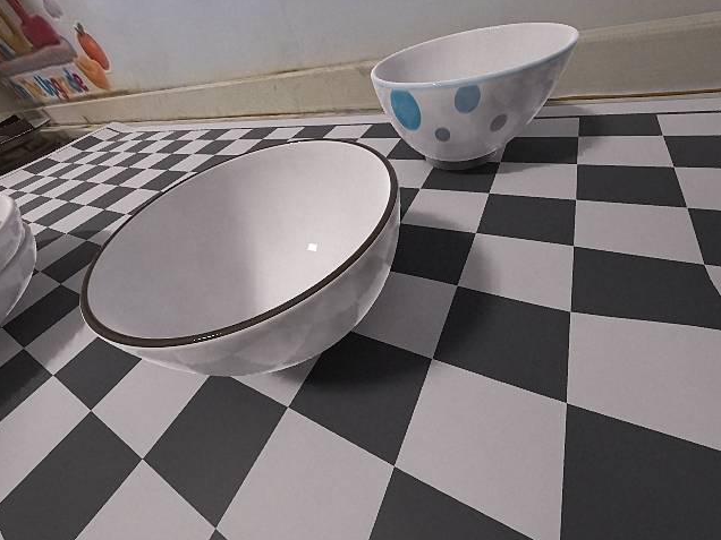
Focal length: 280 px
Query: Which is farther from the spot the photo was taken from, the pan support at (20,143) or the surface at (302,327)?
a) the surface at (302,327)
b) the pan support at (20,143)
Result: b
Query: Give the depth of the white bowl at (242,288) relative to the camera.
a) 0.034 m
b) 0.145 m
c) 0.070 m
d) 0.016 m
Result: b
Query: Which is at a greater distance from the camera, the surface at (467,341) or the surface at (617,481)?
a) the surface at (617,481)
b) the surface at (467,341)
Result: b
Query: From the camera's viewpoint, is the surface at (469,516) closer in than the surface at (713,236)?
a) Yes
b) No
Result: a
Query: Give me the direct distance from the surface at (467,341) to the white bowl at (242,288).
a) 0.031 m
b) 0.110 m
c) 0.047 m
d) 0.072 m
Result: b
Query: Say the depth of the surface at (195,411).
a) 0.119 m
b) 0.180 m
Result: a
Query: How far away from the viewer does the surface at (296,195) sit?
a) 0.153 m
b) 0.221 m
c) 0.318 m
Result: a
